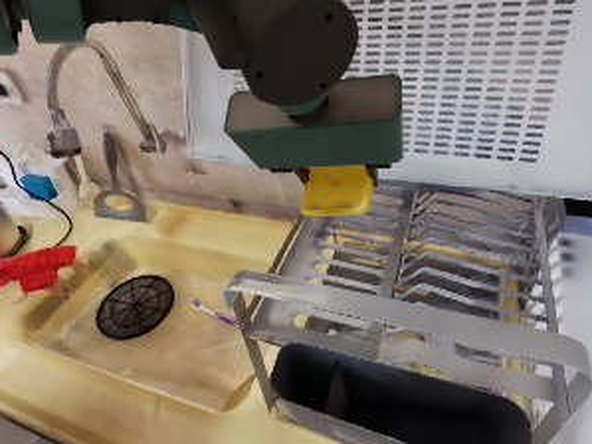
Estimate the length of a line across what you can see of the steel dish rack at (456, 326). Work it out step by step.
Actual size ≈ 33.5 cm
Opposite edges: (223, 292), (558, 328)
Size in the image = √((558 − 223)² + (328 − 292)²) = 337 px
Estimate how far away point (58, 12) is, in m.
0.139
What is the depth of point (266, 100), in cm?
17.7
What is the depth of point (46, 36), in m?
0.148
